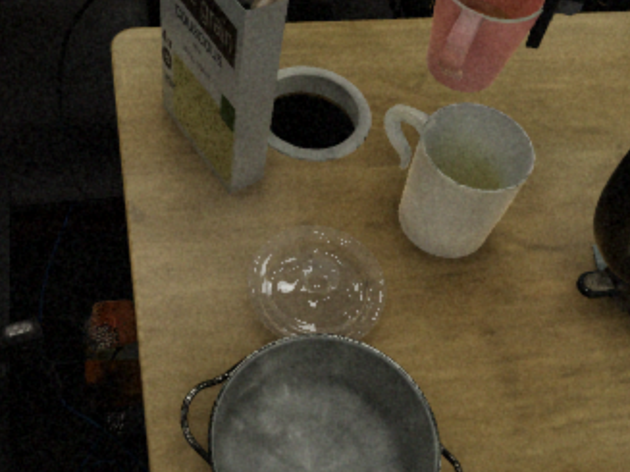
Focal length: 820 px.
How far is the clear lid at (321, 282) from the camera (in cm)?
52.3
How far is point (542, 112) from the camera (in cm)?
65.4
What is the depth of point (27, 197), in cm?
137.3
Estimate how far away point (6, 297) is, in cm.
59.2
